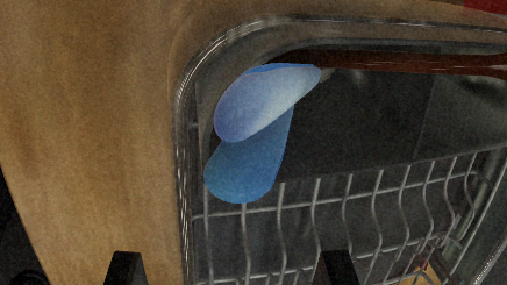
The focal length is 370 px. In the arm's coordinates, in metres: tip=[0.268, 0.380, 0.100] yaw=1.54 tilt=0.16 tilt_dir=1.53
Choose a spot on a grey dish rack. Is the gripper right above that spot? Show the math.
Grey dish rack: pixel (258, 240)
Spot straight below the gripper: (215, 194)
Error right in the image ≈ 0.057 m
Error up in the image ≈ -0.186 m
Image right, in the arm's axes = (cos(yaw), sin(yaw)) = (cos(1.54), sin(1.54)) = (0.031, 1.000)
Image up, in the arm's axes = (-sin(yaw), cos(yaw)) = (-1.000, 0.031)
Move = error right * image right + error up * image up = 0.057 * (0.031, 1.000) + (-0.186) * (-1.000, 0.031) = (0.188, 0.051) m
New position = tip + move = (0.268, 0.380) + (0.188, 0.051) = (0.456, 0.431) m
Distance to move = sqrt(0.188^2 + 0.051^2) = 0.195 m
Lined up (within 0.02 m)? 0.195 >= 0.02, so no
